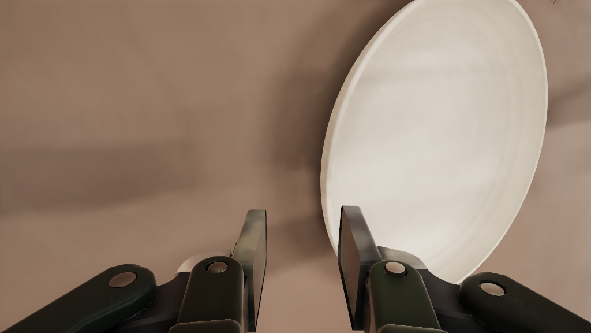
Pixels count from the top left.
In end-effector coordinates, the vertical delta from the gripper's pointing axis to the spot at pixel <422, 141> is 0.007 m up.
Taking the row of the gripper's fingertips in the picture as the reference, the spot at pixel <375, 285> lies below it.
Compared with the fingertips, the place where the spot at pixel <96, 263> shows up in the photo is lower.
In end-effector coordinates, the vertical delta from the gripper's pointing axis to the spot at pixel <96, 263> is 0.027 m down.
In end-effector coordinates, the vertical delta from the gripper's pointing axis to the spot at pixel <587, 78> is 0.044 m up.
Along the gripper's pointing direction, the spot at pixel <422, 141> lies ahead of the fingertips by 0.110 m.
